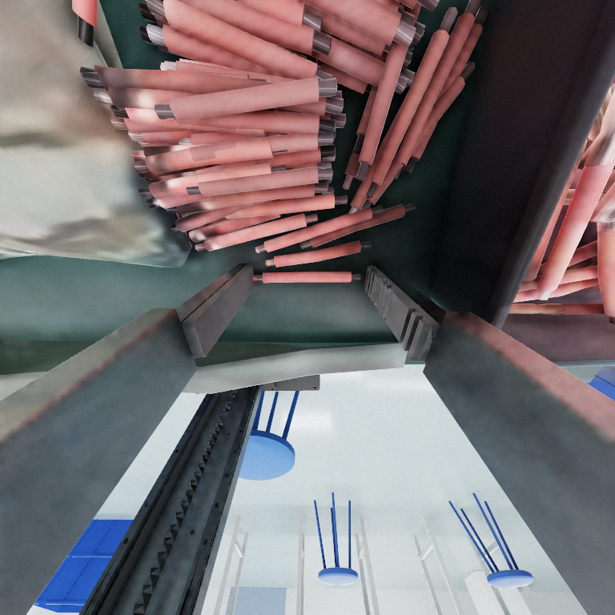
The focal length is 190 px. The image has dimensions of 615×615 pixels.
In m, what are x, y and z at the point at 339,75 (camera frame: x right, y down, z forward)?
(0.011, -0.077, 0.063)

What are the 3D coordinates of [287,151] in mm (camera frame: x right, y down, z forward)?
(-6, -49, 60)

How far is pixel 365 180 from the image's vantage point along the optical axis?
7.4cm

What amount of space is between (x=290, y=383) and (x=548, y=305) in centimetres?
70.5

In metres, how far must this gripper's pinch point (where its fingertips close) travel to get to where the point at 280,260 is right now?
0.017

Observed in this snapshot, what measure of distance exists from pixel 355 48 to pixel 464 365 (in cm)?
8.9

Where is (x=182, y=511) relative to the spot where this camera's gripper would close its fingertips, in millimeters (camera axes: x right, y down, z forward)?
(-210, 355, 218)

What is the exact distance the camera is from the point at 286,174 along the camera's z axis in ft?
0.202

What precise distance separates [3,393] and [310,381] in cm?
67.3

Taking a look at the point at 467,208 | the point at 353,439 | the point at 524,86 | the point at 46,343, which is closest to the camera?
the point at 524,86

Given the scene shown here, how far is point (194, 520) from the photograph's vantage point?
0.328m

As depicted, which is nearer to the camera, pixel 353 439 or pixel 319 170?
pixel 319 170

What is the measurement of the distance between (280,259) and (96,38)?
91 mm

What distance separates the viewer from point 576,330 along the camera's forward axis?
76 millimetres

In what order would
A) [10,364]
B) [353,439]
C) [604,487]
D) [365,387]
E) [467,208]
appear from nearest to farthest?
1. [604,487]
2. [467,208]
3. [10,364]
4. [365,387]
5. [353,439]

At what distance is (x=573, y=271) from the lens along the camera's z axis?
69 millimetres

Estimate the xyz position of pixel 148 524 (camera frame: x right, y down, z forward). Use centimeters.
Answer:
(-26.2, 35.7, 31.2)

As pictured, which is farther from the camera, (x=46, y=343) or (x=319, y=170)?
(x=46, y=343)

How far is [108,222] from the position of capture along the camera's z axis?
0.064 m

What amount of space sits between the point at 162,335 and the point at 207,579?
0.456m

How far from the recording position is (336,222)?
0.080 metres

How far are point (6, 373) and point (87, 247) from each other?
0.269ft

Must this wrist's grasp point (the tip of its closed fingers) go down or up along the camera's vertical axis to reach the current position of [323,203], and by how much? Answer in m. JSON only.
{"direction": "up", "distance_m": 0.024}

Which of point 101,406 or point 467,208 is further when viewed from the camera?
point 467,208

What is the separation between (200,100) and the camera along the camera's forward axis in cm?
5.0

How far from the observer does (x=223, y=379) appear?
9.2 cm

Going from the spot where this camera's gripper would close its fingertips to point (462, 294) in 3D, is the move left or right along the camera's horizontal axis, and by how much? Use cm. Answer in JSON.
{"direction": "right", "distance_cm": 5.8}
